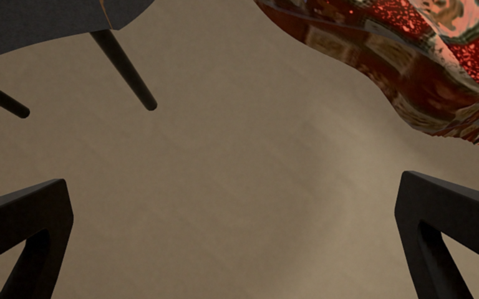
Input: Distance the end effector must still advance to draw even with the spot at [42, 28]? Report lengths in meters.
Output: 0.178
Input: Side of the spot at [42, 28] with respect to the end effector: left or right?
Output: left
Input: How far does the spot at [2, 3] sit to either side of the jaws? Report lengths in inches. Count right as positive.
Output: -5.1
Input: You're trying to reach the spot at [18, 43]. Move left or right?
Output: left
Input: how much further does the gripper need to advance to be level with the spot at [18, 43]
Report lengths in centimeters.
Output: 18.1
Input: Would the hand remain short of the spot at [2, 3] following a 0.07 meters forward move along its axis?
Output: Yep.
